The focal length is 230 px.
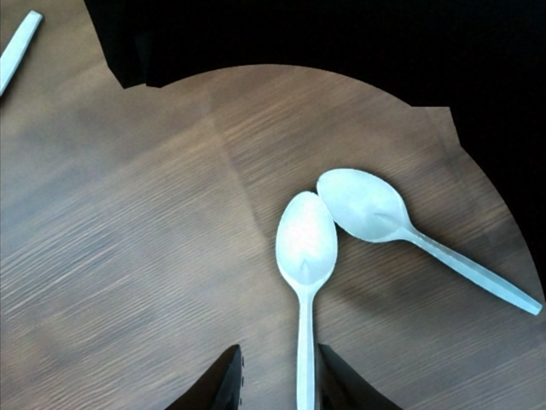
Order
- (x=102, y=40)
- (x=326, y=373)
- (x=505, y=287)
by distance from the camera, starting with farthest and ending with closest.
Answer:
1. (x=505, y=287)
2. (x=326, y=373)
3. (x=102, y=40)

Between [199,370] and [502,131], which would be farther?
[199,370]

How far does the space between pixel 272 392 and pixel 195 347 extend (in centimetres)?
6.0

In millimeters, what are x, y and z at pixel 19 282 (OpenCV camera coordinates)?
(-171, 52, 155)

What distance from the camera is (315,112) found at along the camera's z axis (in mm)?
150

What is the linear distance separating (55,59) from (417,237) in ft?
0.843

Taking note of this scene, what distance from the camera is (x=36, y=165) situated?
15.3 centimetres

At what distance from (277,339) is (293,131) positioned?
0.138 m

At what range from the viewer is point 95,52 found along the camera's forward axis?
0.151m

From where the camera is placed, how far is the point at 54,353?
0.156 metres

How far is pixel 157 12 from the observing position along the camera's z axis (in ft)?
0.045

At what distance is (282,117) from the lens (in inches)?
5.91

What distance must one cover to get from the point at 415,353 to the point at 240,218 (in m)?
0.147

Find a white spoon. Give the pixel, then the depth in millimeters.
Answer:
(383, 220), 144 millimeters

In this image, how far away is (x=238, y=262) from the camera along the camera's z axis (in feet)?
0.502

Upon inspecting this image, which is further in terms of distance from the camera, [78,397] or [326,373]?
[78,397]

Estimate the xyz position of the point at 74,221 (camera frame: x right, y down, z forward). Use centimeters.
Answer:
(-13.2, 1.1, 15.4)

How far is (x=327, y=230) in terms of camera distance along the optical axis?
0.462 ft
